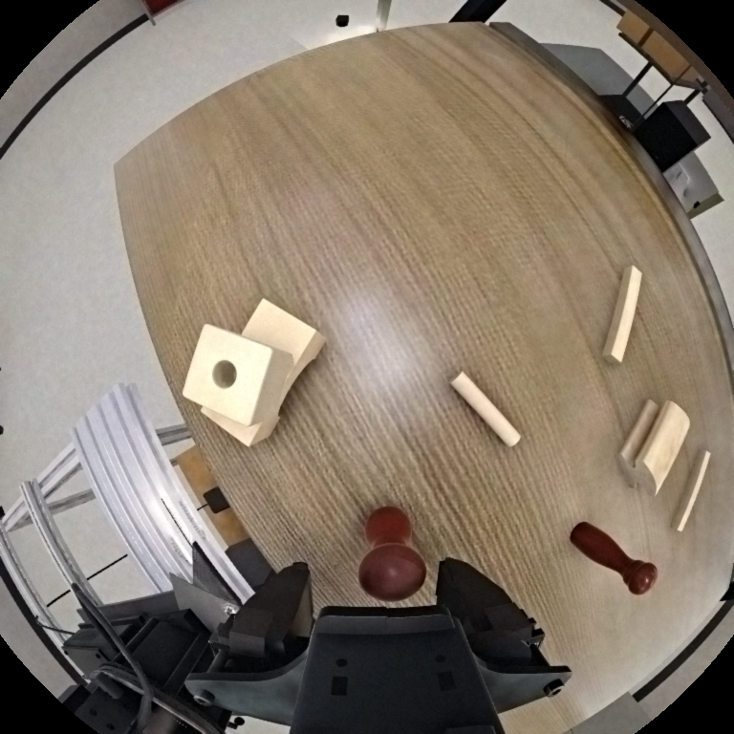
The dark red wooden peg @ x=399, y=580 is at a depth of 98 millimetres.
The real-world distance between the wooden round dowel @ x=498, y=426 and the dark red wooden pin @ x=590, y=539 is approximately 97 millimetres.
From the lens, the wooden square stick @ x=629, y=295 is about 147 millimetres away.
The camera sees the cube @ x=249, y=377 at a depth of 101 millimetres.
